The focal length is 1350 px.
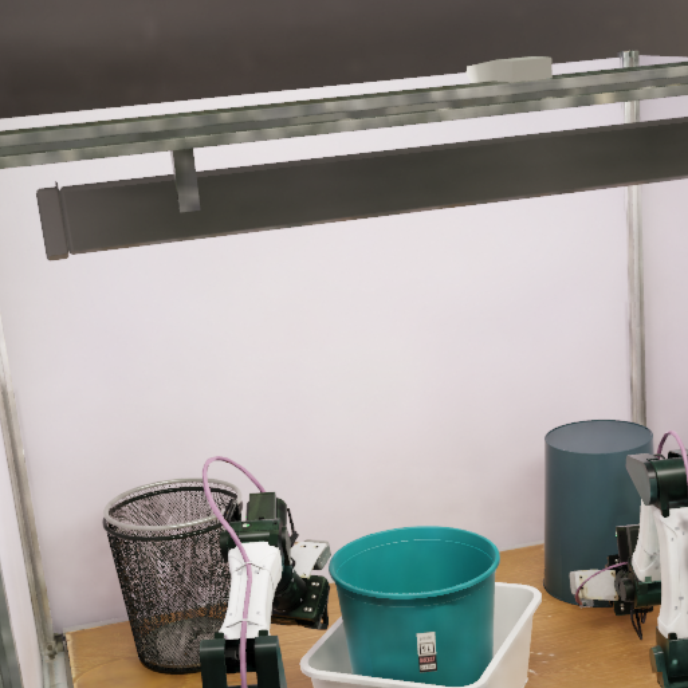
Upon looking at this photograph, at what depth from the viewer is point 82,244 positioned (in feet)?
4.347

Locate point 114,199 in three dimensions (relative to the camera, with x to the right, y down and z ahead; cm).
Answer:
(-22.3, -14.0, 133.8)

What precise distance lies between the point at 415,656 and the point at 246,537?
317mm

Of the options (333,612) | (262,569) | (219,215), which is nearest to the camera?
(219,215)

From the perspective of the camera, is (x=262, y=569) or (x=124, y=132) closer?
(x=124, y=132)

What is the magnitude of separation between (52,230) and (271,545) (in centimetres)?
54.4

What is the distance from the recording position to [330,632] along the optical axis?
1993 millimetres

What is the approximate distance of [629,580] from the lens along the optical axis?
2.060 meters

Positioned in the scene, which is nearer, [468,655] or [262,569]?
[262,569]

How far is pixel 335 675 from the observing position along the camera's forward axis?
1.860 metres

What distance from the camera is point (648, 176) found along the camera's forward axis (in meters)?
1.453

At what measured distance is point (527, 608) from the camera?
2011 mm

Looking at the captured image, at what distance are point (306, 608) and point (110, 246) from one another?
70.2 centimetres

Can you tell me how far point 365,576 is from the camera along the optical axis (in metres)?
2.017

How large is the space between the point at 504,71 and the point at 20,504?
4.524 feet

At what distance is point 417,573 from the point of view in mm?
2045

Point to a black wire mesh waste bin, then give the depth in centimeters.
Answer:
(166, 538), 216.7 centimeters

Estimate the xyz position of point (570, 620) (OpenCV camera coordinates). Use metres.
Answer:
(0.398, 0.484, 2.323)
